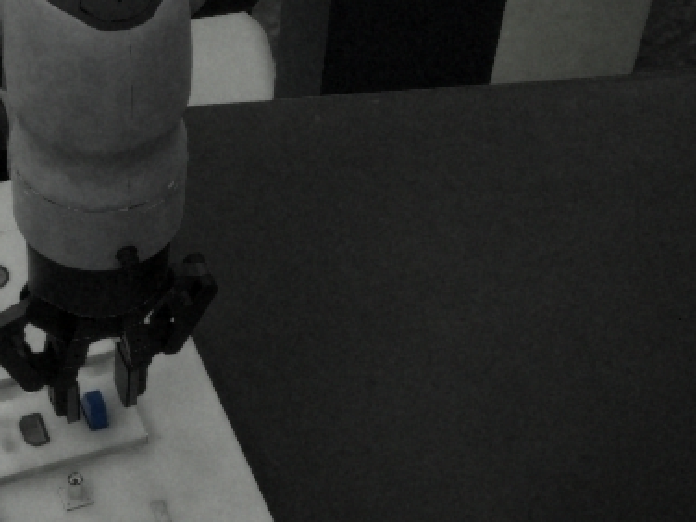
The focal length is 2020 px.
Looking at this photo, what's the depth of the spot at (509, 87) (centimetres)? Say it as you would aloud. -> One hundred forty-one centimetres.
Tell me the distance between the spot at (80, 245) and the spot at (639, 474). In centimetres, please. Say it as you would aloud. -> Forty centimetres.
If I'm looking through this camera, how far away is the spot at (80, 245) (centimetres)? Say it as you would aloud. -> Ninety-nine centimetres.
Is the spot at (437, 24) further away from the camera than the spot at (119, 471)? -> Yes.
I'd like the distance from the camera to the spot at (332, 206). In centimetres, please. Say it as you would aloud. -> One hundred thirty-two centimetres.
Give me the depth of the spot at (339, 465). In centimetres, please. Say it as you would aloud. -> One hundred twenty centimetres.
I'd like to know the distance between the spot at (119, 471) and the spot at (509, 87). In centimetres, please. Say it as you would aloud. -> Forty-two centimetres.
Range to the spot at (639, 474) (centimetres)? Say it as you would aloud. -> One hundred twenty-one centimetres.
